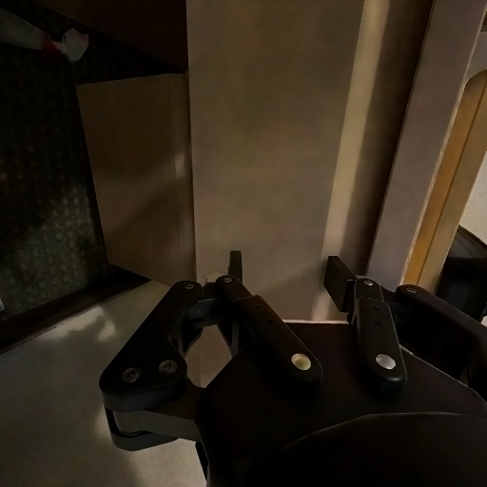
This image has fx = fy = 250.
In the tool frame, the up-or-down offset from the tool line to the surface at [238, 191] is 4 centimetres up.
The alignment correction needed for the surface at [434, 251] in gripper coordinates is 20 centimetres right and 4 centimetres down.
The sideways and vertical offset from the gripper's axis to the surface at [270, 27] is 1 centimetre left and 13 centimetres up.
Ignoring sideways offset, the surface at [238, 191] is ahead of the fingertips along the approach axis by 2 centimetres.
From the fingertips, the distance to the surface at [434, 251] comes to 23 centimetres.
